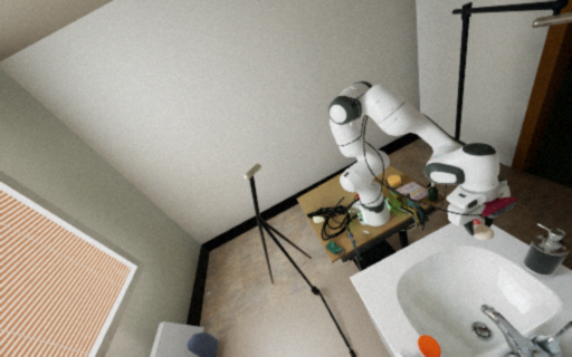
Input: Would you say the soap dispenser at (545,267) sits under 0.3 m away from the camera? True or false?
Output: False
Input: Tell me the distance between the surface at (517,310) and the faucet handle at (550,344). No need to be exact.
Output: 0.20 m
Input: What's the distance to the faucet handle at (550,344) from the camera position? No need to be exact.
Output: 0.49 m
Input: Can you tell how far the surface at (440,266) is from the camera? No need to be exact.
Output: 0.79 m
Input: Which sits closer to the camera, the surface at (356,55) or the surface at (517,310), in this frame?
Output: The surface at (517,310)
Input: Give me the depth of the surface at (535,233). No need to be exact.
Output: 1.41 m
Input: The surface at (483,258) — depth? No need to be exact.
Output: 0.74 m
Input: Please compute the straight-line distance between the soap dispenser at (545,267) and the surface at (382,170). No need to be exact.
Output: 0.55 m
